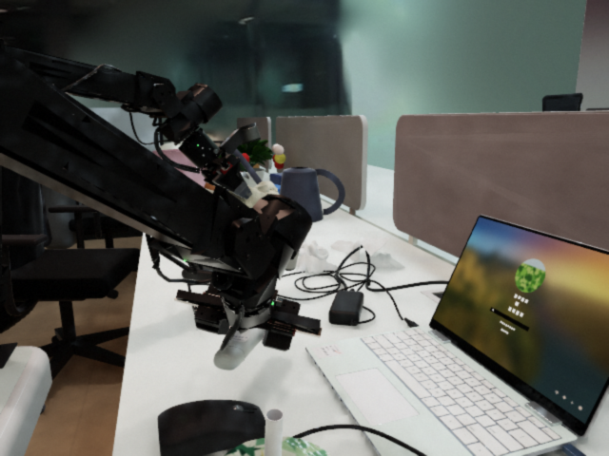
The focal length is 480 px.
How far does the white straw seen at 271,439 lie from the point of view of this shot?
11.9 inches
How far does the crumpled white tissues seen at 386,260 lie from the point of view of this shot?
43.7 inches
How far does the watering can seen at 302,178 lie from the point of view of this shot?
61.7 inches
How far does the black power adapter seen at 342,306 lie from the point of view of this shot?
32.3 inches
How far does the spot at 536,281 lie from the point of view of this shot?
24.4 inches
